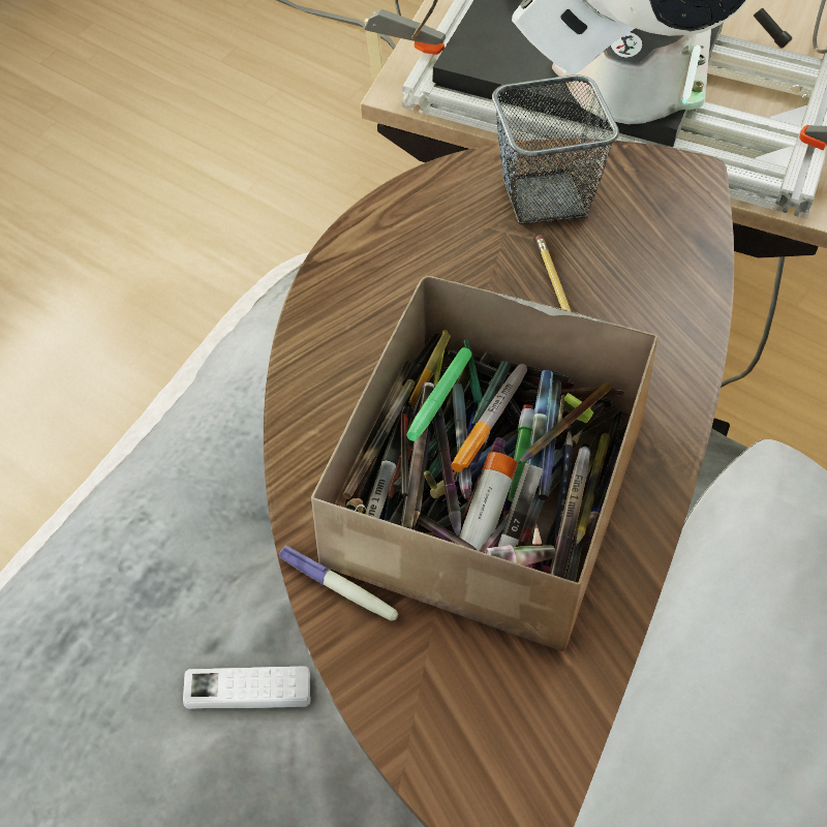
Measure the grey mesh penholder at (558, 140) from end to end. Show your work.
Real span ~ 13.7 cm
Edge pixels: (550, 77), (570, 219)
Span in the image = sqrt((570 - 550)**2 + (219 - 77)**2) = 143 px
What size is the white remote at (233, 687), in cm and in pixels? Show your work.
Real span ~ 14.1 cm
Edge pixels: (184, 688), (309, 686)
Span in the image = sqrt((309 - 184)**2 + (688 - 686)**2) = 125 px
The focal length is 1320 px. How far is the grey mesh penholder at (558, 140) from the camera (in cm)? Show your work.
Depth = focal length * real span / span in the image = 1320 * 13.7 / 143 = 126.5 cm
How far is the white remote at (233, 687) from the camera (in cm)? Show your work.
Depth = focal length * real span / span in the image = 1320 * 14.1 / 125 = 148.9 cm
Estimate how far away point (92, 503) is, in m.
1.689
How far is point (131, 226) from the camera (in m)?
2.593
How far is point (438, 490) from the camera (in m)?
1.037
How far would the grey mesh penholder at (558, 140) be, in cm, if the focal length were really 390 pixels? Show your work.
Depth = focal length * real span / span in the image = 390 * 13.7 / 143 = 37.4 cm
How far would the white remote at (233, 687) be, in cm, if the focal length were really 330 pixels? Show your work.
Depth = focal length * real span / span in the image = 330 * 14.1 / 125 = 37.2 cm
